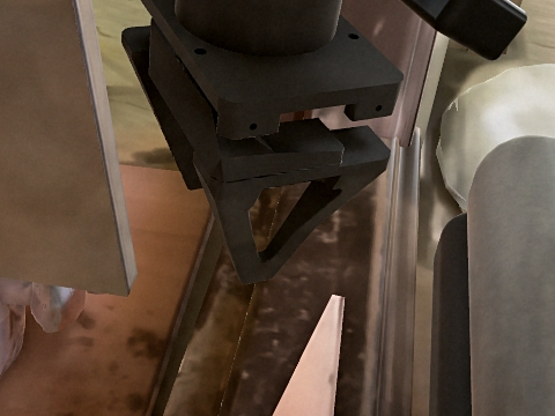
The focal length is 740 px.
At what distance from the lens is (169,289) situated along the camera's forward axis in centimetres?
59.6

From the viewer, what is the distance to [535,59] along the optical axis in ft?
3.399

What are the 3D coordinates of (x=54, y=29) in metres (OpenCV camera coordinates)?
(-0.097, -0.078, 0.323)

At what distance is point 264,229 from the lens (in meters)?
0.584

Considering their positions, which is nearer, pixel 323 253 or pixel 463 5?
pixel 463 5

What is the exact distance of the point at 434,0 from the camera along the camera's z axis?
27.7 centimetres

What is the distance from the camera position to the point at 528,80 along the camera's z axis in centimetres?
89.4

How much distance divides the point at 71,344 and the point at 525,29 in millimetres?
857

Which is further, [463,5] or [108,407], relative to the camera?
[108,407]

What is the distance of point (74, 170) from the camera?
379 millimetres

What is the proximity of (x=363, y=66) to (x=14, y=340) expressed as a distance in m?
0.374

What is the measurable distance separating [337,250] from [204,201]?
18.4 cm

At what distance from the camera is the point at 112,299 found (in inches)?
22.89

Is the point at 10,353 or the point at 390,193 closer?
the point at 10,353

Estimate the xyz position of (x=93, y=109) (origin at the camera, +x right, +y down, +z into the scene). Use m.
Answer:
(-0.087, -0.047, 0.350)

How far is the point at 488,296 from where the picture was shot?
40.6cm

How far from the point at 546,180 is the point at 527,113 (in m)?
0.379

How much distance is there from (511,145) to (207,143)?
12.48 inches

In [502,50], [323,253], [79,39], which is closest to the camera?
[502,50]

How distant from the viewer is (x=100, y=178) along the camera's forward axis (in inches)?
14.95

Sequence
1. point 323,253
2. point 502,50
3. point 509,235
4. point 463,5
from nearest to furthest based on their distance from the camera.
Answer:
point 463,5
point 502,50
point 509,235
point 323,253

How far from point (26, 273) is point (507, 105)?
57.6cm

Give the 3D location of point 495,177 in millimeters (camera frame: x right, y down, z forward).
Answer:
(140, -20, 480)
